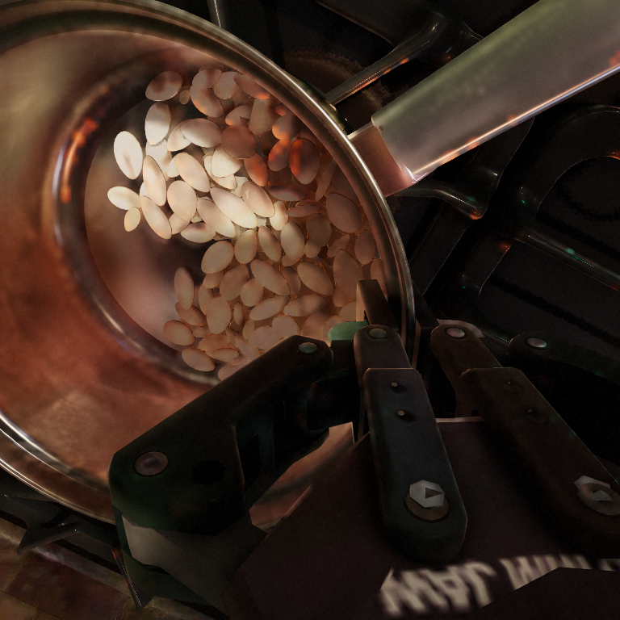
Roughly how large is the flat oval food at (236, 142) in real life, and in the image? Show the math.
Real size: about 1.4 cm
Endpoints: (222, 147), (254, 137)
Apparent size = sqrt((254 - 222)^2 + (147 - 137)^2) = 34 px
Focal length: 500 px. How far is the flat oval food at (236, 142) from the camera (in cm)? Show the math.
Depth = focal length * real size / apparent size = 500 * 1.4 / 34 = 20.6 cm
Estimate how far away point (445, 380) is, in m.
0.13
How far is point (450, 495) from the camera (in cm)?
7.4
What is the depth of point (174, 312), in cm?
26.0
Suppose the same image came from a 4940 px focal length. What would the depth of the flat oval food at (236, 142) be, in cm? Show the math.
Depth = focal length * real size / apparent size = 4940 * 1.4 / 34 = 203.4 cm
